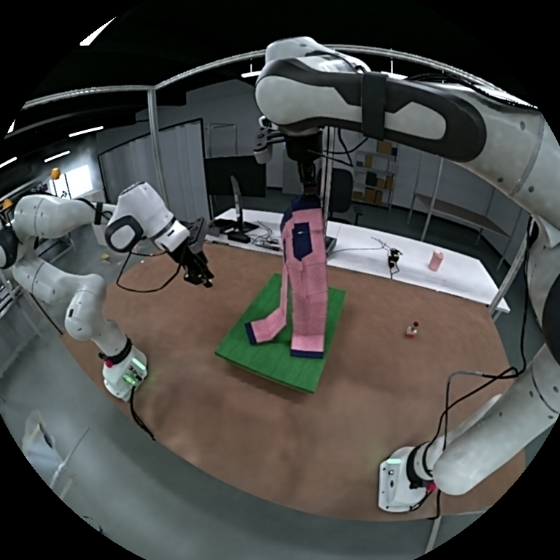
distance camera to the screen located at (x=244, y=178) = 139.8 cm
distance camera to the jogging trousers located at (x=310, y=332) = 68.7 cm
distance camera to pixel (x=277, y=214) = 196.3 cm
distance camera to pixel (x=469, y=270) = 126.0 cm
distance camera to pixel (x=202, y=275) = 57.9 cm
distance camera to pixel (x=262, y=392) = 64.6 cm
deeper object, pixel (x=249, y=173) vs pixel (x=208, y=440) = Pixel (x=249, y=173)
